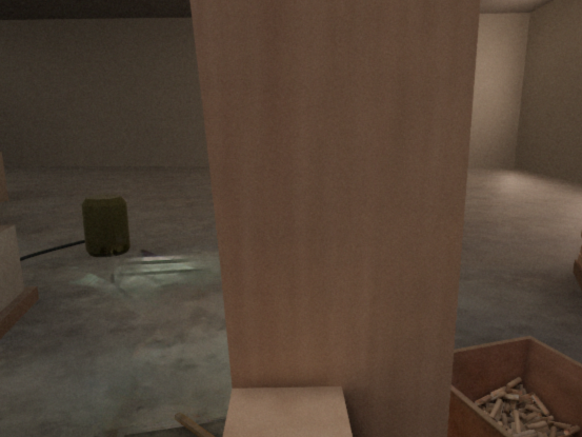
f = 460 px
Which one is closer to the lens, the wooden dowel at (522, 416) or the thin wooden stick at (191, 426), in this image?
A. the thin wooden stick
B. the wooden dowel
B. the wooden dowel
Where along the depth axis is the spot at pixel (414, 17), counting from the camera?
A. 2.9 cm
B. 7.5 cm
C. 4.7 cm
B. 7.5 cm
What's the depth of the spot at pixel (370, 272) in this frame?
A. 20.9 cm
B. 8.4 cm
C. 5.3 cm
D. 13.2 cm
B. 8.4 cm
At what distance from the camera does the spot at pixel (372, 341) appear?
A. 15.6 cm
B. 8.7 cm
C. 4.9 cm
B. 8.7 cm
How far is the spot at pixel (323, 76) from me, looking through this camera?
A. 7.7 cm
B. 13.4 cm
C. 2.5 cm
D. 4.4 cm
A. 7.7 cm
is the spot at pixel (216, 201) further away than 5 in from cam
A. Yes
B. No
B. No
